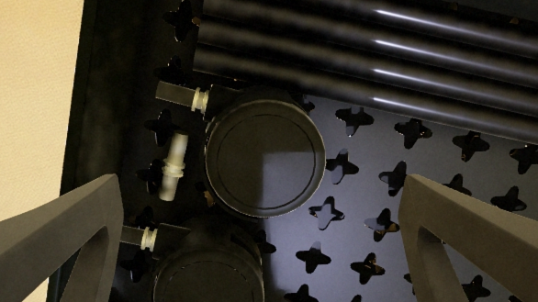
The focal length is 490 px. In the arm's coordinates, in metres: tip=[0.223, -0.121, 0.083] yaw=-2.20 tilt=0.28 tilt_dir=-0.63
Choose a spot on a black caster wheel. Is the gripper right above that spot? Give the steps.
Black caster wheel: at (218, 263)
Going straight down, the gripper lands at: (256, 151)
Gap right in the image: about -0.014 m
Gap up in the image: about -0.045 m
Image right, in the arm's axes = (cos(yaw), sin(yaw)) = (cos(-2.20), sin(-2.20)) = (-0.589, -0.808)
Image up, in the arm's axes = (-sin(yaw), cos(yaw)) = (0.808, -0.589)
Move = gap right * image right + gap up * image up = -0.014 * (-0.589, -0.808) + (-0.045) * (0.808, -0.589) = (-0.028, 0.038) m
Goal = tip + move = (0.223, -0.121) + (-0.028, 0.038) = (0.195, -0.083) m
Length of the move = sqrt((-0.028)^2 + 0.038^2) = 0.047 m
Lined up (within 0.02 m)? 0.047 >= 0.02, so no
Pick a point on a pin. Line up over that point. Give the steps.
Pin: at (169, 184)
Going straight down, the gripper lands at: (256, 151)
Gap right in the image: about -0.036 m
Gap up in the image: about -0.021 m
Image right, in the arm's axes = (cos(yaw), sin(yaw)) = (cos(-2.20), sin(-2.20)) = (-0.589, -0.808)
Image up, in the arm's axes = (-sin(yaw), cos(yaw)) = (0.808, -0.589)
Move = gap right * image right + gap up * image up = -0.036 * (-0.589, -0.808) + (-0.021) * (0.808, -0.589) = (0.004, 0.041) m
Goal = tip + move = (0.223, -0.121) + (0.004, 0.041) = (0.227, -0.080) m
Length of the move = sqrt(0.004^2 + 0.041^2) = 0.041 m
Already lined up (within 0.02 m)? 0.041 >= 0.02, so no
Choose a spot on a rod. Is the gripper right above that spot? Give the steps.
Rod: at (398, 7)
Going straight down, the gripper lands at: (256, 151)
Gap right in the image: about 0.053 m
Gap up in the image: about 0.048 m
Image right, in the arm's axes = (cos(yaw), sin(yaw)) = (cos(-2.20), sin(-2.20)) = (-0.589, -0.808)
Image up, in the arm's axes = (-sin(yaw), cos(yaw)) = (0.808, -0.589)
Move = gap right * image right + gap up * image up = 0.053 * (-0.589, -0.808) + 0.048 * (0.808, -0.589) = (0.008, -0.071) m
Goal = tip + move = (0.223, -0.121) + (0.008, -0.071) = (0.231, -0.192) m
Length of the move = sqrt(0.008^2 + (-0.071)^2) = 0.071 m
Lined up (within 0.02 m)? 0.071 >= 0.02, so no
